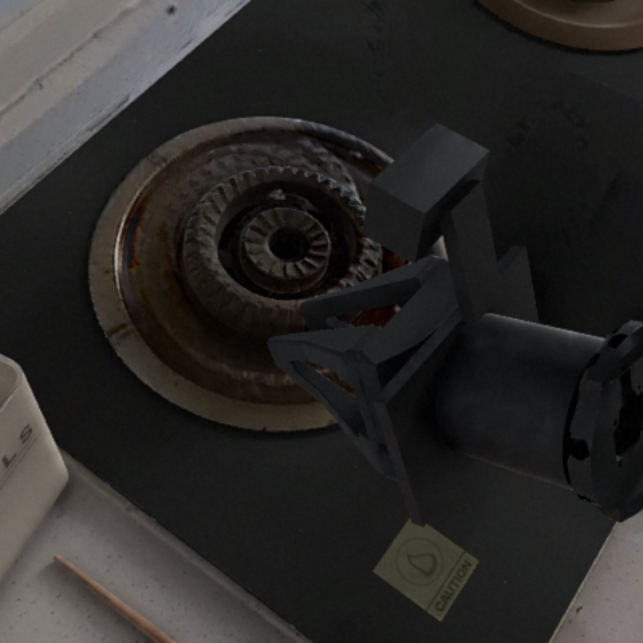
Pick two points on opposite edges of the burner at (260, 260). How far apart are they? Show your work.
Actual span ~ 11.6 cm
Endpoints: (205, 308), (346, 189)
Span in the image = sqrt((346 - 205)**2 + (308 - 189)**2) = 185 px
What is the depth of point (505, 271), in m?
0.388
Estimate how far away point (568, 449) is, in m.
0.339
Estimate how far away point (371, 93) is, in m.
0.675
